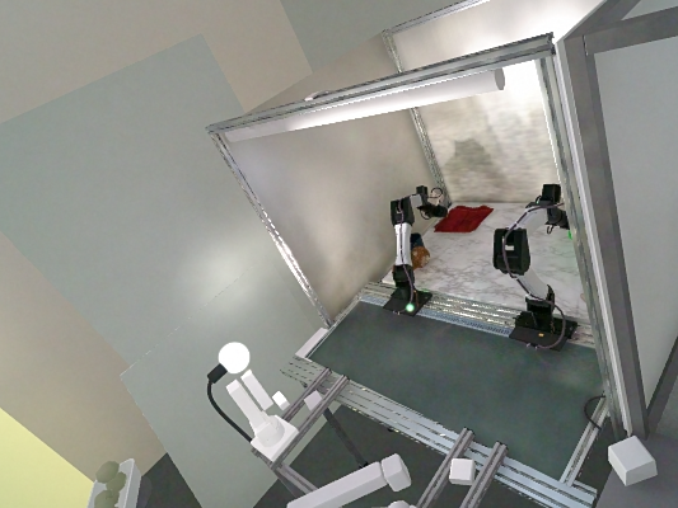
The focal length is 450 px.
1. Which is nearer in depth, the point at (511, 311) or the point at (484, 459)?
the point at (484, 459)
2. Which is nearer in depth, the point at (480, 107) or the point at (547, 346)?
the point at (547, 346)
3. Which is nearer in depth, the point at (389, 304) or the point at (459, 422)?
the point at (459, 422)
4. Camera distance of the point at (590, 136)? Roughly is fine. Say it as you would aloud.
seventy-one centimetres
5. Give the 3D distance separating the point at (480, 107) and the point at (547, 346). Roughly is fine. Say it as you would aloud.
one hundred seventeen centimetres
